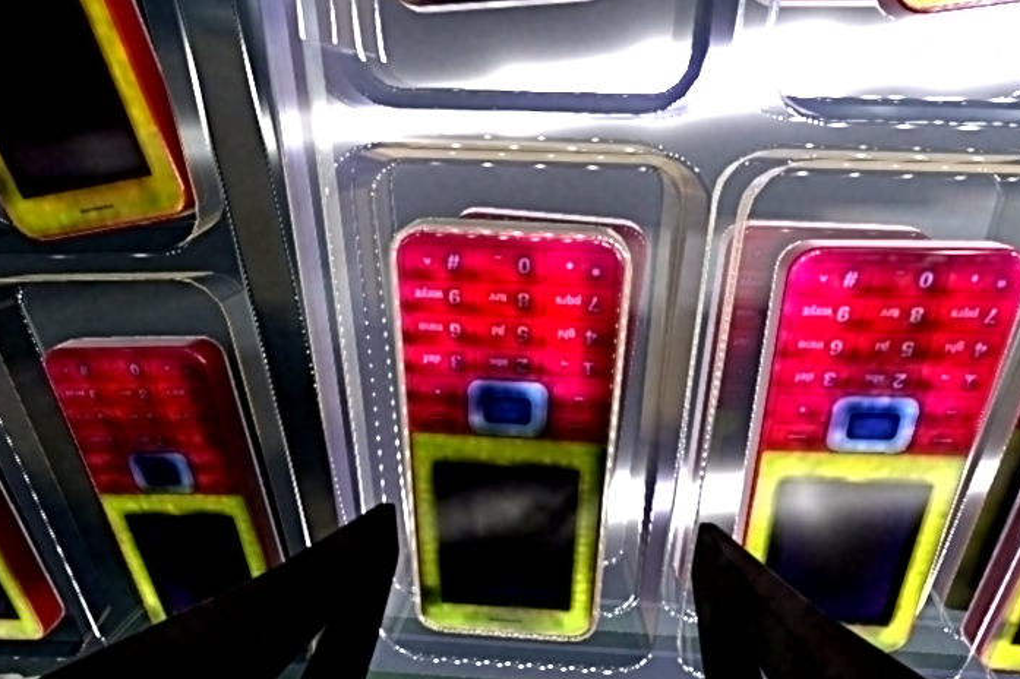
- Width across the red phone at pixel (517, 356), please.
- 51mm
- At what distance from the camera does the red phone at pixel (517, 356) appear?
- 130mm
